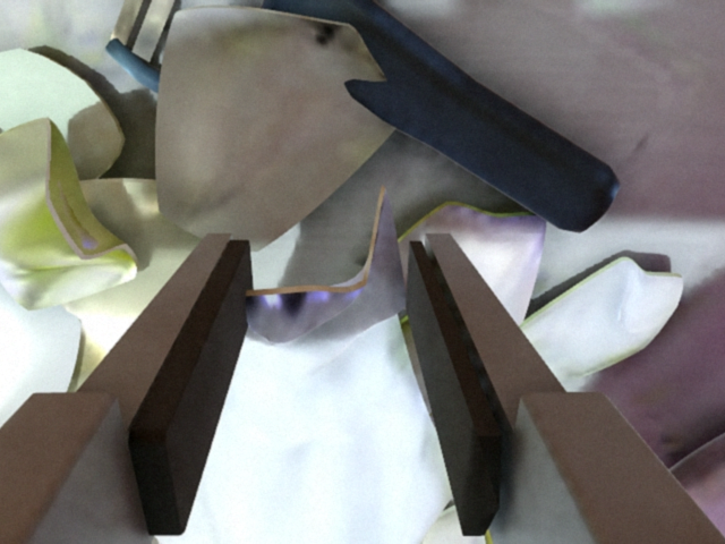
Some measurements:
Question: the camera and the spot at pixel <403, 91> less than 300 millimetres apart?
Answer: Yes.

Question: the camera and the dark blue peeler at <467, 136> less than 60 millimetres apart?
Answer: No.

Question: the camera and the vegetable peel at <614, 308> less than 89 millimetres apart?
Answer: No.

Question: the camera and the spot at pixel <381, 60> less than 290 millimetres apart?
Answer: Yes.

